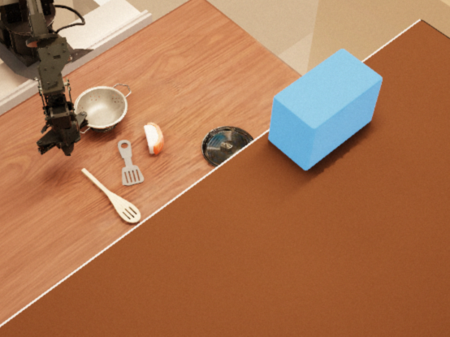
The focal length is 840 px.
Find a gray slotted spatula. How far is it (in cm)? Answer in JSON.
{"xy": [127, 151], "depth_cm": 148.9}
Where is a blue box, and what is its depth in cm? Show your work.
Pixel: (306, 111)
Opposite edges: (275, 145), (372, 69)
Size in pixels = sqrt((372 - 275)^2 + (145 - 69)^2) = 123 px
Physical size ≈ 19.6 cm
Depth = focal length * physical size / size in pixels = 840 * 19.6 / 123 = 133.9 cm
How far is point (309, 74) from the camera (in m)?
1.328
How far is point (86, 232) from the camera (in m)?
1.391
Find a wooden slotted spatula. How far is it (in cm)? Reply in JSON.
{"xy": [123, 205], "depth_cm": 141.7}
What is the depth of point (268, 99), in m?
1.568
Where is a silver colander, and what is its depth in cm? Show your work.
Pixel: (101, 115)
Opposite edges: (100, 86), (106, 132)
Size in pixels = sqrt((106 - 100)^2 + (132 - 86)^2) = 46 px
Physical size ≈ 8.6 cm
Depth = focal length * physical size / size in pixels = 840 * 8.6 / 46 = 157.0 cm
